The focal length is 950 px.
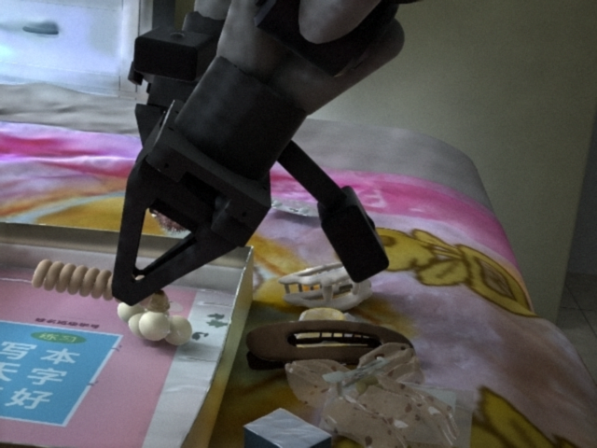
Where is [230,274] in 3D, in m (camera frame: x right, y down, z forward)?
(-0.053, 0.040, 0.741)

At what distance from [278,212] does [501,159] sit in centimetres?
135.5

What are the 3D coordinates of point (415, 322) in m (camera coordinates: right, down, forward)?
(0.088, 0.074, 0.713)

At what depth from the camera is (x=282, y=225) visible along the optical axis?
93.3cm

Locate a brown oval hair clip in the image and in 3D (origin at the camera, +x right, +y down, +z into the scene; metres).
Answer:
[262, 341], at (-0.023, 0.075, 0.608)

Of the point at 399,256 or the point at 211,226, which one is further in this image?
the point at 399,256

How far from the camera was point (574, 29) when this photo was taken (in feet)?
7.00

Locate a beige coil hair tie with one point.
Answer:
(100, 284)

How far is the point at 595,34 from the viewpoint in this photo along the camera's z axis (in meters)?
2.13

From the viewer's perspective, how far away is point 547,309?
7.636ft

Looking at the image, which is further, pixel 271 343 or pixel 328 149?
pixel 328 149

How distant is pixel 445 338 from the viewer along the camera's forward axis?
67.7 centimetres

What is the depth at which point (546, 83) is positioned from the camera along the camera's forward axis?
7.134ft

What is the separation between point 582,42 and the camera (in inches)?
84.27

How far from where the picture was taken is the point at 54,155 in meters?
1.11

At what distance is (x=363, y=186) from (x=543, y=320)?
354mm

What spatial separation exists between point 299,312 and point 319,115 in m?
1.56

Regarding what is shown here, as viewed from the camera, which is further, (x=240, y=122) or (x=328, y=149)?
(x=328, y=149)

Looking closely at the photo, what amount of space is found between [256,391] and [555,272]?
1.82 meters
